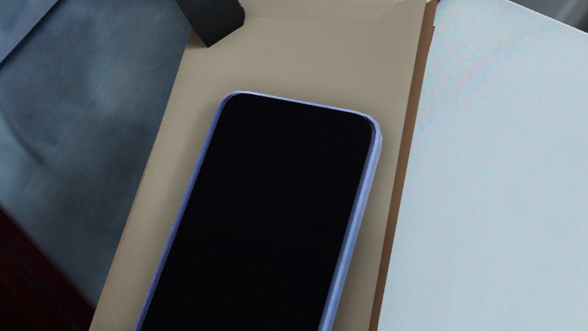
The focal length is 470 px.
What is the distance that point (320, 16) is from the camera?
234 millimetres

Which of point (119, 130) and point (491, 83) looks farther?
point (119, 130)

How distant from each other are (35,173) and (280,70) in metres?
0.38

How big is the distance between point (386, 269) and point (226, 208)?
0.232 feet

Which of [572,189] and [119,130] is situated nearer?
[572,189]

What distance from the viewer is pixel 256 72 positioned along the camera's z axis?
0.767ft

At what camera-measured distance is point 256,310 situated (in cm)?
18.6

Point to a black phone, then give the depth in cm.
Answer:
(289, 259), 18.9 cm

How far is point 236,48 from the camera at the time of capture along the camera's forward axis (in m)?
0.24

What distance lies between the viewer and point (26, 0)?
546 millimetres

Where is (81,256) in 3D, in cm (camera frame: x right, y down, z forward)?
(-20.8, 8.9, 45.9)

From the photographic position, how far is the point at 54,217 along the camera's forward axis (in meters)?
0.48

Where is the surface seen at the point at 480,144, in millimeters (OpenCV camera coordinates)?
(98, -11, 254)

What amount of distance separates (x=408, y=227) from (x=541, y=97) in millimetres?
98

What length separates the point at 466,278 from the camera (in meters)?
0.23

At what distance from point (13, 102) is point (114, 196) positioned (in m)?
0.19

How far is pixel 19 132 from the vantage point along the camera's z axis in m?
0.52

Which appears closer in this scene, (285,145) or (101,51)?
(285,145)
